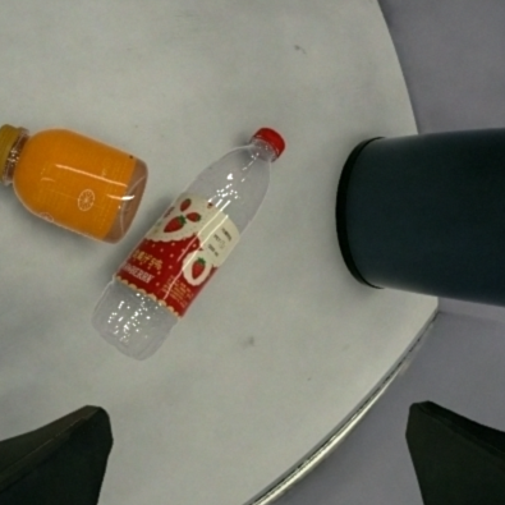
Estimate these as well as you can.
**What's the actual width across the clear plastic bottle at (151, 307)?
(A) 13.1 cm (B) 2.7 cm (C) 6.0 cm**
C

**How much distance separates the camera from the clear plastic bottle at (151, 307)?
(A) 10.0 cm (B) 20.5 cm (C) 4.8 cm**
B

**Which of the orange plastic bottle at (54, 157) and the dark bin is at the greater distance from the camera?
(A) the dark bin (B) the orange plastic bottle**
A

